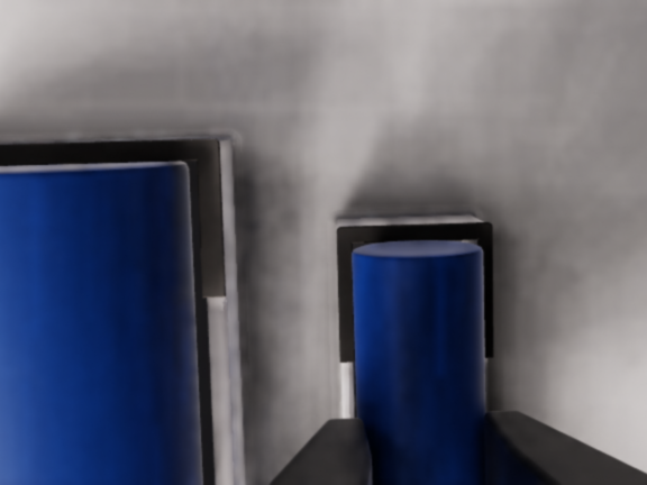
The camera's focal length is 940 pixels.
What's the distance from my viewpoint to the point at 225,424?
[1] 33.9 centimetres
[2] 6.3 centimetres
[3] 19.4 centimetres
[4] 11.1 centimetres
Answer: 4
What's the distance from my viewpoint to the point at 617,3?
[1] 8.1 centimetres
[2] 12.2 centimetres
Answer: 2
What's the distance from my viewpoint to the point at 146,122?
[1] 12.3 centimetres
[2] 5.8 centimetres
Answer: 1
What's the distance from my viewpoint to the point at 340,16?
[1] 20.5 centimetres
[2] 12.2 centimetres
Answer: 2
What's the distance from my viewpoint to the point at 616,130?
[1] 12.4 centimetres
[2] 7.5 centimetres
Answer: 1
